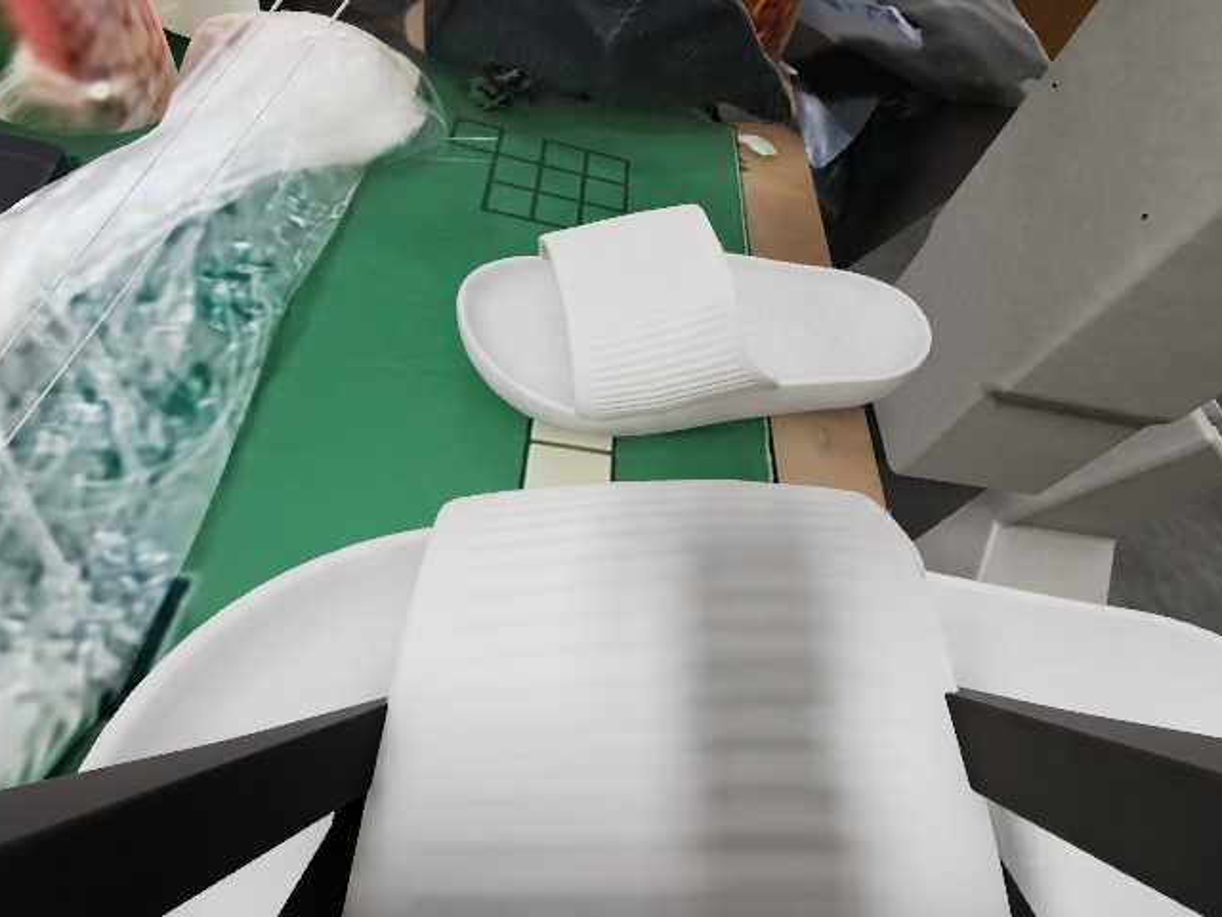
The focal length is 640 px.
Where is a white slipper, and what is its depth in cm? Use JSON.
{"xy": [648, 329], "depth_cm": 27.2}
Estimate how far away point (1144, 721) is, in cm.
15.2
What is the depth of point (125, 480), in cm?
23.7
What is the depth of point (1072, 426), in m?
0.48
